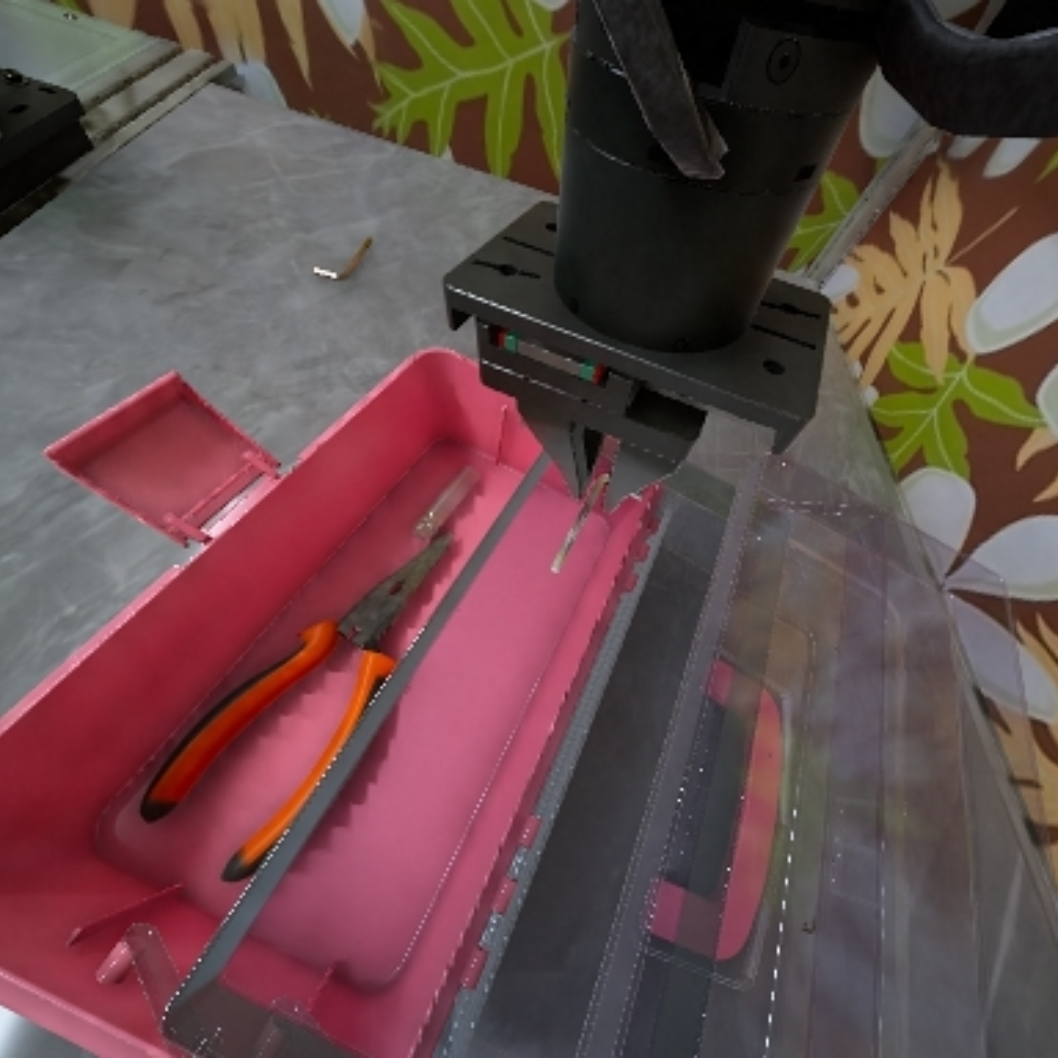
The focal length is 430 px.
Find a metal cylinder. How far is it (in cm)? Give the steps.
Position in the image: (455, 494)
Edge pixels: (418, 537), (473, 468)
Size in the image = √((473 − 418)² + (537 − 468)²) = 88 px
Physical size ≈ 5.6 cm
Depth = focal length × physical size / size in the image = 430 × 5.6 / 88 = 27.4 cm
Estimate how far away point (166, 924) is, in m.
0.147
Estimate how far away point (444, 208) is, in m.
0.430
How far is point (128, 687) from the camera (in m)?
0.155
